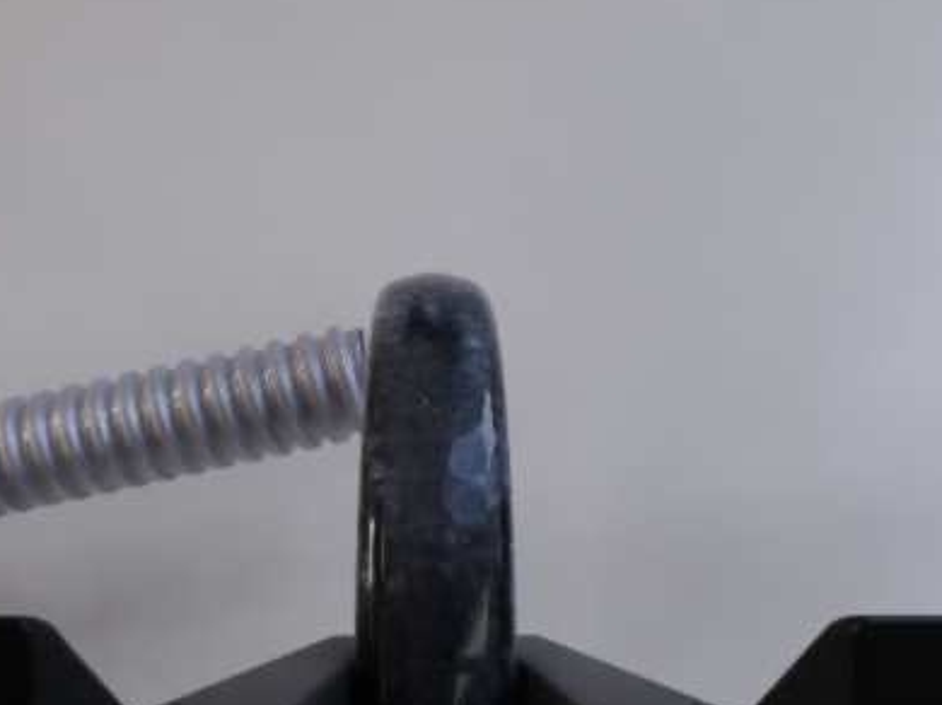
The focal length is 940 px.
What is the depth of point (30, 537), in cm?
24.9
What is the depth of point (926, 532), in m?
0.222
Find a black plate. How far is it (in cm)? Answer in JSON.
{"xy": [426, 653], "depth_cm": 8.3}
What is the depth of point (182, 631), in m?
0.231
